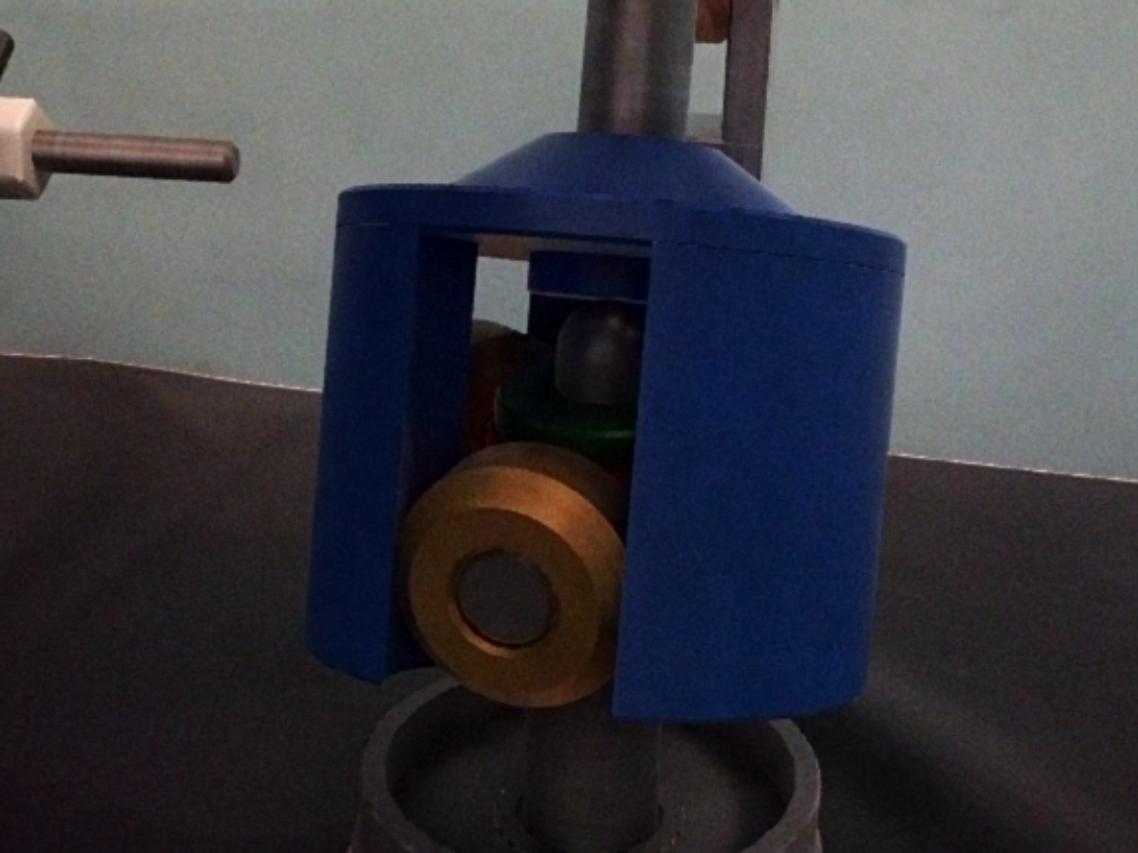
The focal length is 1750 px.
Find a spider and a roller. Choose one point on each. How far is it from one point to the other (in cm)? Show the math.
Spider: pixel (487, 595), depth ≈ 16.7 cm
Roller: pixel (564, 536), depth ≈ 16.2 cm
Offset across the image ≈ 1.0 cm
Depth offset = 16.7 - 16.2 = 0.5 cm
Total distance = √(offset across the image² + depth offset²) = √(1.0² + 0.5²) = 1.1 cm
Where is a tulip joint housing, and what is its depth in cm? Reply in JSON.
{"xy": [818, 338], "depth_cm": 17.0}
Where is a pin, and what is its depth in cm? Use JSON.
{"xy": [2, 162], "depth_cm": 24.1}
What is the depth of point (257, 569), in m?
0.463
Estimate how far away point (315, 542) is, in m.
0.183
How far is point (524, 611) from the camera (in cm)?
16.7
